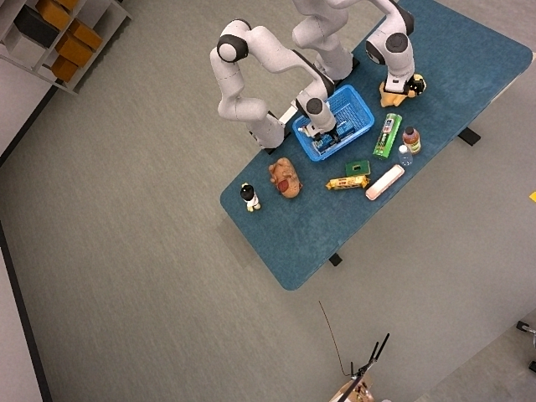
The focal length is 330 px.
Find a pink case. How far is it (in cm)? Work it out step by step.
Location: (372, 190)
Endpoints: (367, 197), (401, 167)
Apparent size = sqrt((401 - 367)^2 + (197 - 167)^2) = 45 px
Actual size: about 19.9 cm
Distance from the camera = focal length * actual size / apparent size = 330 * 19.9 / 45 = 145.9 cm
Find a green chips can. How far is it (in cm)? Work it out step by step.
Location: (387, 142)
Endpoints: (378, 159), (395, 114)
Apparent size = sqrt((395 - 378)^2 + (159 - 114)^2) = 48 px
Actual size: about 21.1 cm
Distance from the camera = focal length * actual size / apparent size = 330 * 21.1 / 48 = 145.1 cm
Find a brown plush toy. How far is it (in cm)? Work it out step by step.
Location: (287, 188)
Endpoints: (274, 163), (297, 194)
Apparent size = sqrt((297 - 274)^2 + (194 - 163)^2) = 39 px
Actual size: about 20.4 cm
Distance from the camera = focal length * actual size / apparent size = 330 * 20.4 / 39 = 172.6 cm
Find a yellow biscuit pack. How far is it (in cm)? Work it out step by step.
Location: (343, 183)
Endpoints: (326, 185), (369, 180)
Apparent size = sqrt((369 - 326)^2 + (185 - 180)^2) = 43 px
Actual size: about 19.9 cm
Distance from the camera = focal length * actual size / apparent size = 330 * 19.9 / 43 = 152.7 cm
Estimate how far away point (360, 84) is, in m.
1.696
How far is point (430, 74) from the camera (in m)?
1.545
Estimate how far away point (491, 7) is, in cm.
219.1
